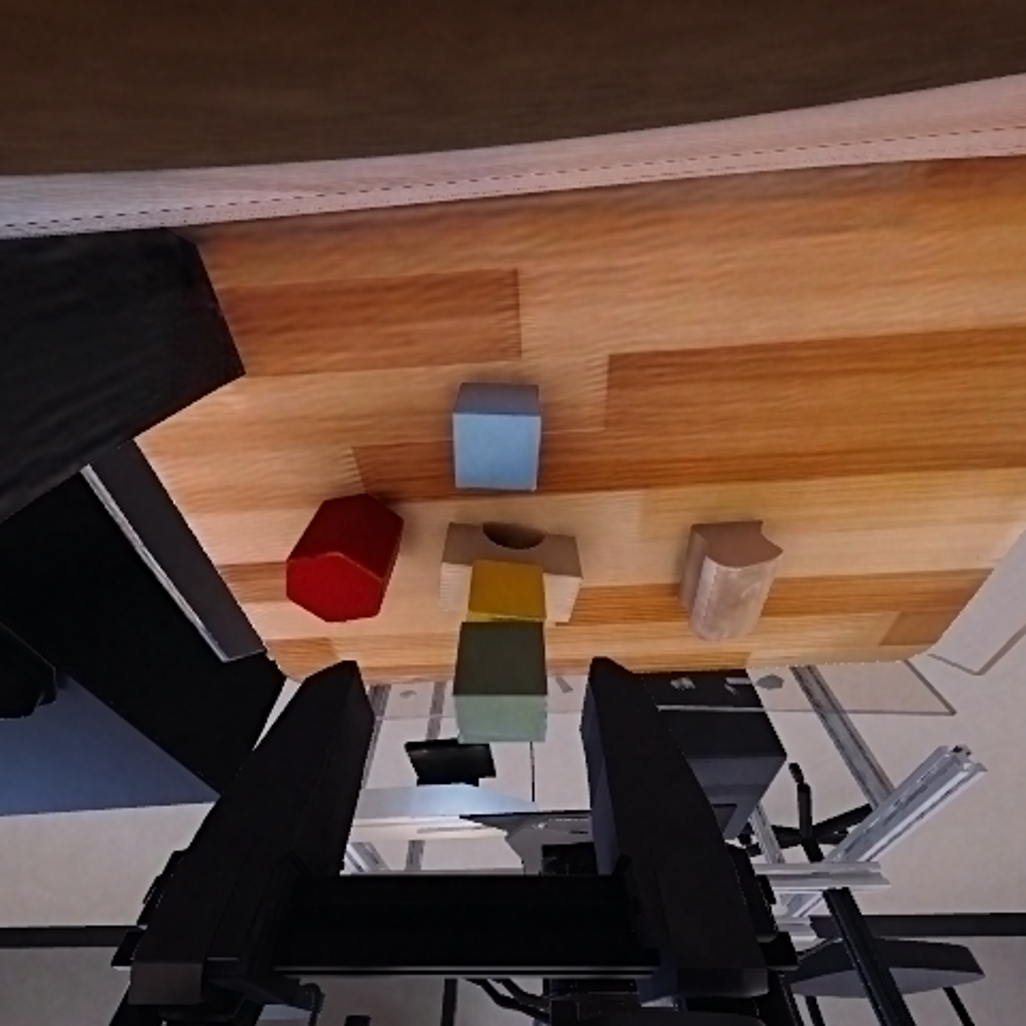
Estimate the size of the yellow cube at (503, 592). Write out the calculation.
Actual size ~ 2.8 cm
Endpoints: (470, 590), (544, 596)
Size in the image = sqrt((544 - 470)**2 + (596 - 590)**2) = 74 px
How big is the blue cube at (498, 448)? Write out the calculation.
Actual size ~ 4.0 cm
Endpoints: (498, 383), (498, 489)
Size in the image = 489 - 383 = 106 px
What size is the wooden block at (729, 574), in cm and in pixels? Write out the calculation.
Actual size ~ 5.8 cm
Endpoints: (716, 642), (740, 521)
Size in the image = sqrt((740 - 716)**2 + (642 - 521)**2) = 123 px
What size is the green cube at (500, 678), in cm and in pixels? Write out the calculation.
Actual size ~ 4.0 cm
Endpoints: (500, 622), (500, 743)
Size in the image = 743 - 622 = 121 px
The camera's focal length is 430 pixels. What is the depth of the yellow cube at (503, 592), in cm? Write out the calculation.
Distance = focal length * actual size / size in the image = 430 * 2.8 / 74 = 16.3 cm
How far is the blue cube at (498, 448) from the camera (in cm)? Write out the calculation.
Distance = focal length * actual size / size in the image = 430 * 4.0 / 106 = 16.2 cm
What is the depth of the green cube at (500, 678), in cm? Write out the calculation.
Distance = focal length * actual size / size in the image = 430 * 4.0 / 121 = 14.2 cm
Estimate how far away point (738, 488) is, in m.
0.193
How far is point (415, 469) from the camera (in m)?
0.187
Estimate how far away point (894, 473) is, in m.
0.188
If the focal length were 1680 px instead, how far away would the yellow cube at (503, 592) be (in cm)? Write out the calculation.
Distance = focal length * actual size / size in the image = 1680 * 2.8 / 74 = 63.6 cm
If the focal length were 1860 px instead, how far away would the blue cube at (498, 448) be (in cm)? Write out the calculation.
Distance = focal length * actual size / size in the image = 1860 * 4.0 / 106 = 70.2 cm
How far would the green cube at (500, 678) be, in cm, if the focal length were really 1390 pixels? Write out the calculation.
Distance = focal length * actual size / size in the image = 1390 * 4.0 / 121 = 46.0 cm
